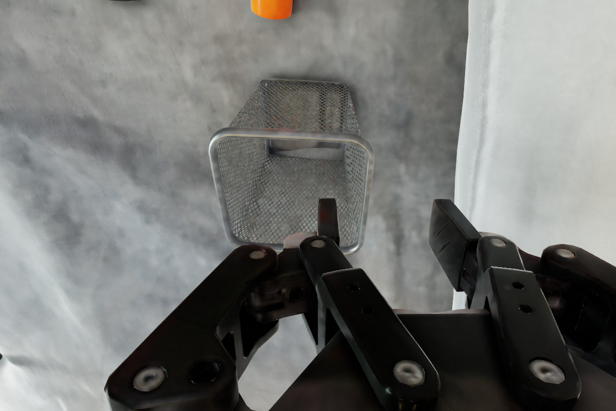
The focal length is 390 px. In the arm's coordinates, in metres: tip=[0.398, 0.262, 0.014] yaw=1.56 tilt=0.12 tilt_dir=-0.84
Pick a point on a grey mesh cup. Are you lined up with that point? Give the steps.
Grey mesh cup: pixel (300, 119)
Where the gripper would land: (373, 161)
Error right in the picture ~ -0.055 m
Error up in the picture ~ -0.006 m, after correcting for the viewing angle (in raw pixels, the point is above the landing spot)
Picture right, in the arm's axes = (cos(yaw), sin(yaw)) = (cos(1.56), sin(1.56)) = (0.011, 1.000)
Picture up, in the arm's axes = (-sin(yaw), cos(yaw)) = (-1.000, 0.011)
Move = error right * picture right + error up * picture up = -0.055 * (0.011, 1.000) + (-0.006) * (-1.000, 0.011) = (0.005, -0.055) m
Goal = tip + move = (0.398, 0.262) + (0.005, -0.055) = (0.403, 0.207) m
Length of the move = sqrt(0.005**2 + (-0.055)**2) = 0.055 m
Lined up (within 0.02 m)? 0.055 >= 0.02, so no
